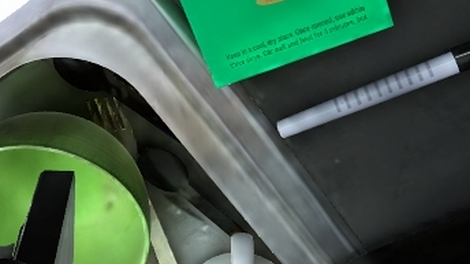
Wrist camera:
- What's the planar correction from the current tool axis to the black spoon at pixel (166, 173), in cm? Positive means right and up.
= (-1.1, -16.1)
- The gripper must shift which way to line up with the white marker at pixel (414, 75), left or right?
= right
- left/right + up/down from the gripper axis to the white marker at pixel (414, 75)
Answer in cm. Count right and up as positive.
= (9.7, -3.2)
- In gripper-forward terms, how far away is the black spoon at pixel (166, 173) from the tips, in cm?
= 35.5
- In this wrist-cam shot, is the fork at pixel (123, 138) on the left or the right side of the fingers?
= left
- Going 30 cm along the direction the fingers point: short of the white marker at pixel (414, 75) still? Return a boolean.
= False
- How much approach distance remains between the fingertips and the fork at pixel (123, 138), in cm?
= 35.4
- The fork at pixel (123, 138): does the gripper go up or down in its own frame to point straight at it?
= down
